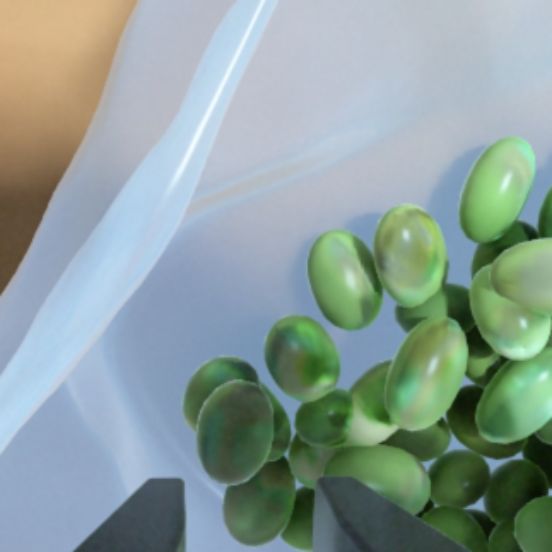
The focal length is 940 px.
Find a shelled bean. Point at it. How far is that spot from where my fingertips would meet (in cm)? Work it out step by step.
Where the fingertips would meet: pixel (248, 521), depth ≈ 10.8 cm
Shelled bean: pixel (219, 429), depth ≈ 12.2 cm
Ahead = object depth − fingertip depth = 12.2 − 10.8 = 1.4 cm
Right of the fingertips ≈ -0.3 cm
Down from the fingertips ≈ -0.9 cm
Total distance = √(ahead² + right² + down²) = √(1.4² + (-0.3)² + (-0.9)²) = 1.7 cm
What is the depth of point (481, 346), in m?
0.125
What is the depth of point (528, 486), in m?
0.131
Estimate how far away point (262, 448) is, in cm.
12.5
